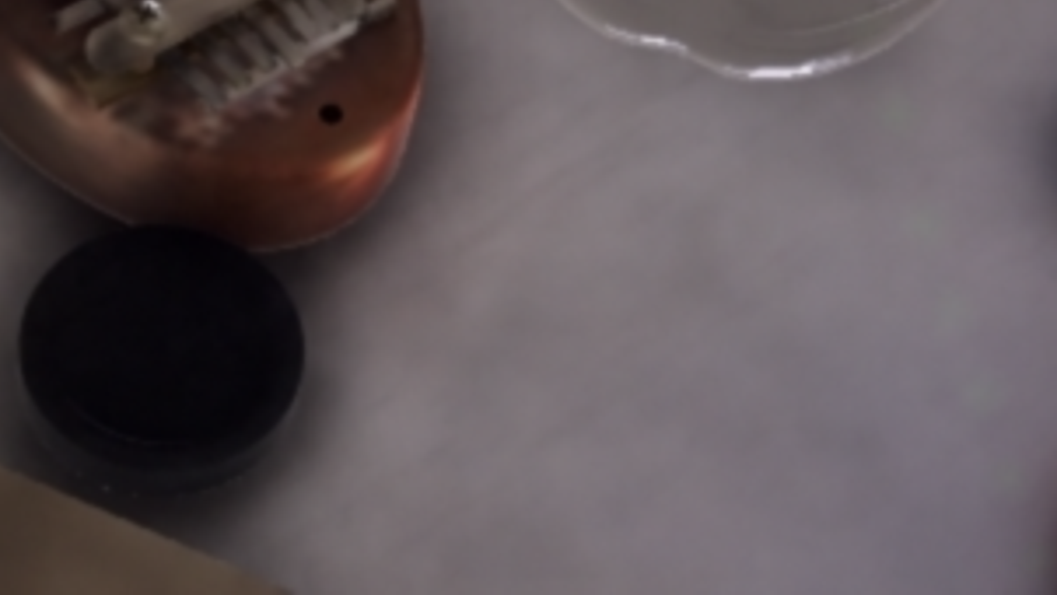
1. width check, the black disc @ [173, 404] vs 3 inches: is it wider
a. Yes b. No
b. No
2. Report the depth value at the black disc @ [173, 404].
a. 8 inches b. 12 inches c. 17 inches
b. 12 inches
